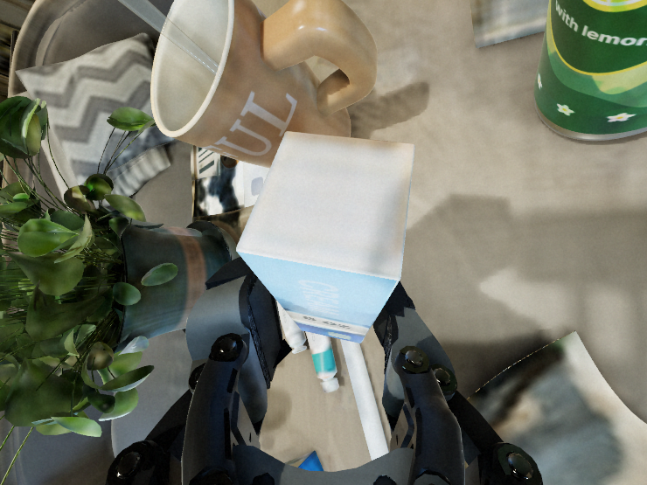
### which one closer to camera, the clear plastic spoon at column 169, row 31 or the white tube at column 326, row 374?
the clear plastic spoon

### What's the camera's distance to the point at column 74, row 273?
19.8 cm

### depth from camera for the long white wrapped straw at column 372, row 422
19.8 cm

### What is the distance between the camera and the green potted plant at column 111, row 252?
24.3 cm

### Can you tell how far the point at column 436, row 190 is from the camera?
18.4 cm

### How far is the point at column 438, row 370 from where the picture was taken?
8.0 cm

### closest to cam between the point at column 579, row 76 and the point at column 520, row 276?
the point at column 579, row 76

